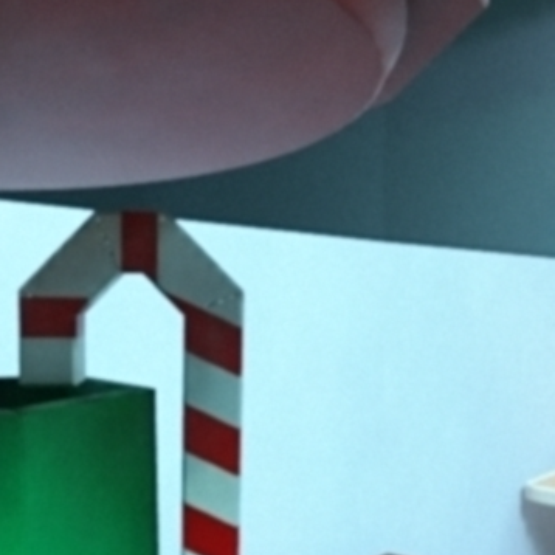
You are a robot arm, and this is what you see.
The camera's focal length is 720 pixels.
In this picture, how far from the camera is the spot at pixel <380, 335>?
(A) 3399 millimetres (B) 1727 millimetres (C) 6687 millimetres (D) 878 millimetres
(D)
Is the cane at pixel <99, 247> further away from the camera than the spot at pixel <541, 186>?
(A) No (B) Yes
(A)
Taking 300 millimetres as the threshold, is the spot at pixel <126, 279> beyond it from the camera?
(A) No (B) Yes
(B)
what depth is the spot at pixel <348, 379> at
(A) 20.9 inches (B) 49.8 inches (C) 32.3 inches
(C)
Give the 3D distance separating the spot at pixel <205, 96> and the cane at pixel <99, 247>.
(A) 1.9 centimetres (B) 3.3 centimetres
(A)
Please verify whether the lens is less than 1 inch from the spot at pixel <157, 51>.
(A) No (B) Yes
(A)
